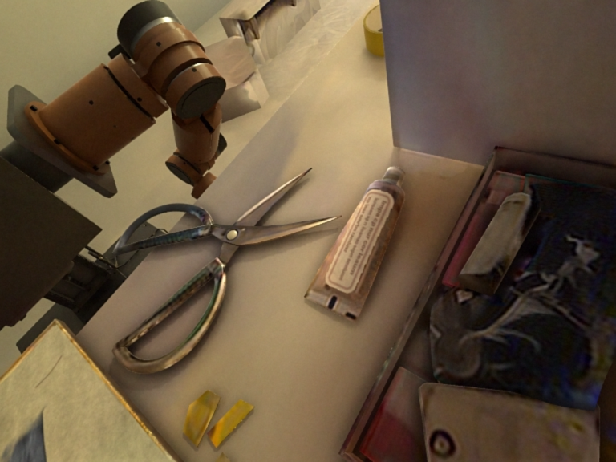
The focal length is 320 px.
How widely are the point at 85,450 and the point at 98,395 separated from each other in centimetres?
3.0

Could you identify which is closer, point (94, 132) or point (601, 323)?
point (601, 323)

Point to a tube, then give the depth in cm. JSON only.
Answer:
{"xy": [342, 282], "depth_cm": 20.9}

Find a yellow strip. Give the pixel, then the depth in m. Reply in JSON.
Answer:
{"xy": [216, 430], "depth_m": 0.186}

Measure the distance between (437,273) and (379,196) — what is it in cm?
6.3

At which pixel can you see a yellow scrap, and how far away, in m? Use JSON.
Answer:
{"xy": [196, 414], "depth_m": 0.194}

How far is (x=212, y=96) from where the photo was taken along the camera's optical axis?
66.8 centimetres

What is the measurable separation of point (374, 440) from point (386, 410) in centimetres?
1.5

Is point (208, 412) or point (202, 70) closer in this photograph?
point (208, 412)

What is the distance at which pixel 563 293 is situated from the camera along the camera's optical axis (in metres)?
0.158

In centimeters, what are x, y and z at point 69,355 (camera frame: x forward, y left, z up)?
(23.6, 17.4, -9.1)

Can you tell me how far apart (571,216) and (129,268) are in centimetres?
115.0

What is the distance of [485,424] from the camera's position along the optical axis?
0.444 feet

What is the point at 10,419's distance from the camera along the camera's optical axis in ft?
0.722

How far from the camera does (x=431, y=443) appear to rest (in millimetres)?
138

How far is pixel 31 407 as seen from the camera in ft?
0.722

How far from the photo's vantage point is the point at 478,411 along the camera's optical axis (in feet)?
0.454

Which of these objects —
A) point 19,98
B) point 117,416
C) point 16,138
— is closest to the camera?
point 117,416

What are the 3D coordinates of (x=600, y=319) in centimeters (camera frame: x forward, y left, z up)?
(14.3, -12.9, -3.9)

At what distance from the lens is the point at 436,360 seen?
165 millimetres

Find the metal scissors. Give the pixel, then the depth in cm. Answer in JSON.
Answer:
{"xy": [246, 237], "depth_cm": 25.3}
